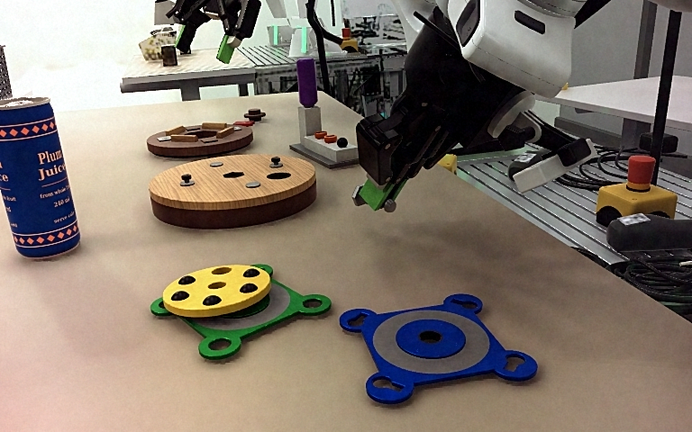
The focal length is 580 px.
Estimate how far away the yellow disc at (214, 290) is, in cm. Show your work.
Actual size: about 7.3 cm
Edges: (163, 301), (270, 280)
Size in the image = sqrt((270 - 163)^2 + (301 - 280)^2) = 109 px
Depth = focal length * actual size / size in the image = 580 * 7.3 / 109 = 38.8 cm
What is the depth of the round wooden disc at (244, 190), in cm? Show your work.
Actual size: about 16.6 cm
Edges: (150, 200), (316, 183)
Size in the image = sqrt((316 - 150)^2 + (200 - 183)^2) = 167 px
Depth = focal length * actual size / size in the image = 580 * 16.6 / 167 = 57.7 cm
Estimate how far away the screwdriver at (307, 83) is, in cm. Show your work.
Actual size: about 6.6 cm
Edges: (305, 58), (309, 107)
Size in the image = sqrt((309 - 305)^2 + (107 - 58)^2) = 49 px
Depth = focal length * actual size / size in the image = 580 * 6.6 / 49 = 78.1 cm
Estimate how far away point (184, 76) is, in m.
1.868
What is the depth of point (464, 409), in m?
0.301
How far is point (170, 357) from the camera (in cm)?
35.8
